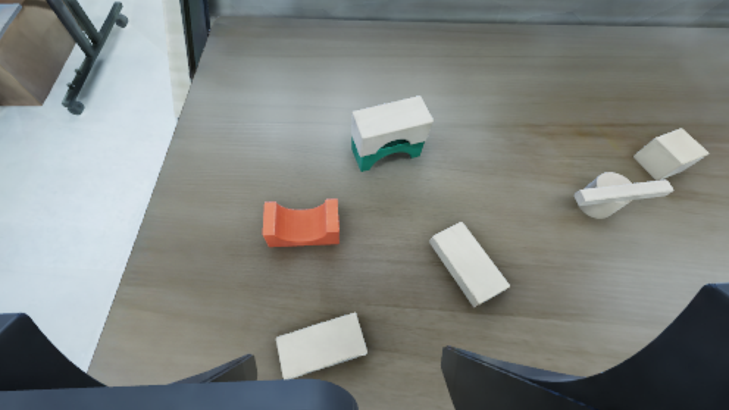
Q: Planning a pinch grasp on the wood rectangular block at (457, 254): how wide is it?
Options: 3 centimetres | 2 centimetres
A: 3 centimetres
